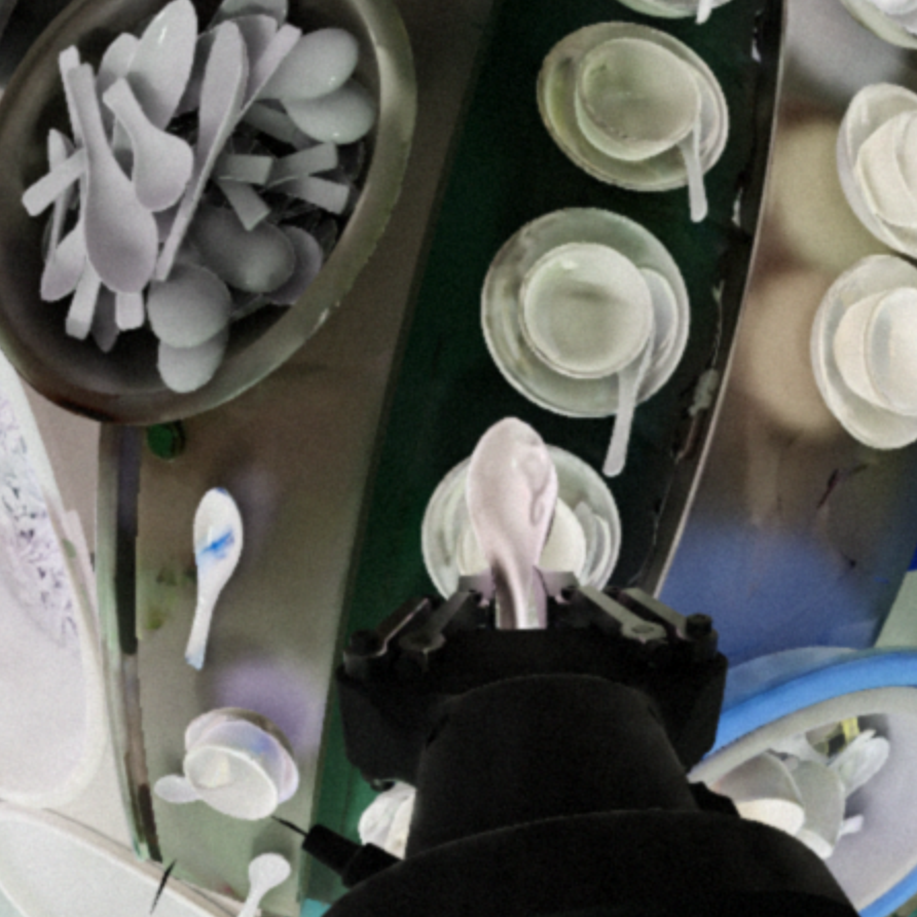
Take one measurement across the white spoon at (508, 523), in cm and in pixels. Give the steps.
True size ≈ 3.3 cm
Opposite edges: (470, 523), (552, 523)
Size in pixels = 552 - 470 = 82 px
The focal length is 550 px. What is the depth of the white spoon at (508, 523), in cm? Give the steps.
Depth = focal length · true size / size in pixels = 550 · 3.3 / 82 = 22.1 cm
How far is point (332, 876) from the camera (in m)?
0.453
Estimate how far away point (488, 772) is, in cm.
6.9
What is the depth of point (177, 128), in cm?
22.7
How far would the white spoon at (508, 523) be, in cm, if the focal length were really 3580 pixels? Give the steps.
Depth = focal length · true size / size in pixels = 3580 · 3.3 / 82 = 144.1 cm
